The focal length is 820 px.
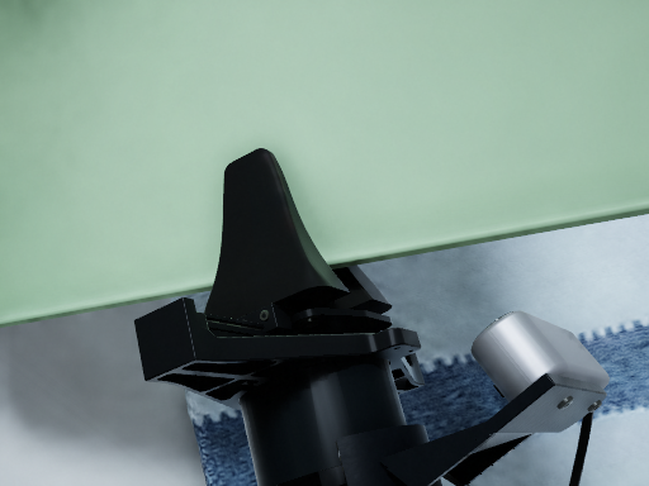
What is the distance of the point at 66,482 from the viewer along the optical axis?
0.483 meters

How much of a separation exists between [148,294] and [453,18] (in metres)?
0.165

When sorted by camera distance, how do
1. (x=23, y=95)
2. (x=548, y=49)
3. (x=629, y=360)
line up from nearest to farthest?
(x=548, y=49), (x=23, y=95), (x=629, y=360)

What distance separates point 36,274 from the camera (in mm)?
393

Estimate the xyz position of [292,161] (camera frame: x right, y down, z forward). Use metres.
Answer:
(-0.013, -0.032, 0.325)

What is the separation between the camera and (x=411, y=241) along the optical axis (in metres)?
0.295

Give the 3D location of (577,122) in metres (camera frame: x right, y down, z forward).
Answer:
(0.084, -0.040, 0.273)

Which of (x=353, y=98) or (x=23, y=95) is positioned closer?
(x=353, y=98)

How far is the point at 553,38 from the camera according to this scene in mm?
276

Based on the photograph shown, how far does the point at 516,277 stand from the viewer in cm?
49.6

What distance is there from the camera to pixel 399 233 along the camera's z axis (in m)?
0.304

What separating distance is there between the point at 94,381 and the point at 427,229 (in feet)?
0.916

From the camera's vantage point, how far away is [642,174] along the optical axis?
26.5 cm

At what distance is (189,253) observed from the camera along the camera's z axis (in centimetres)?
35.0

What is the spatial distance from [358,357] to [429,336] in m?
0.195

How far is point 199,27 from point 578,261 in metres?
0.276

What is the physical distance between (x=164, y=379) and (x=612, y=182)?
15.6 centimetres

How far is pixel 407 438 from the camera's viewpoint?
0.273 meters

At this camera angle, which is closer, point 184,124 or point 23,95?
point 184,124

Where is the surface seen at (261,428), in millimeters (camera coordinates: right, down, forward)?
(-21, 64, 281)

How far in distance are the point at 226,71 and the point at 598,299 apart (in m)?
0.274

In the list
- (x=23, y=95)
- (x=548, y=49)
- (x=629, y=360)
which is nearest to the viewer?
(x=548, y=49)
